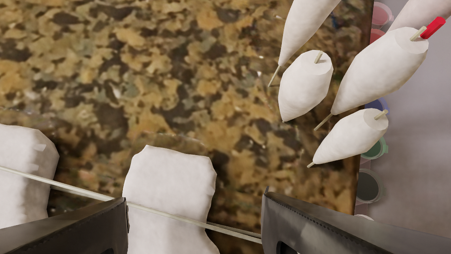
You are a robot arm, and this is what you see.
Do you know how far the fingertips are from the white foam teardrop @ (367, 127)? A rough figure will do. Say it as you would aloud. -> three inches
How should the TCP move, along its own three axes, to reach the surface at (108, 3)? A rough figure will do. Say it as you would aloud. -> left: two inches, up: three inches and forward: five inches
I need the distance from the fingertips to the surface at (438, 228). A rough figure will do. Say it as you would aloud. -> eight inches
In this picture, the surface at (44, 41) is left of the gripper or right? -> left
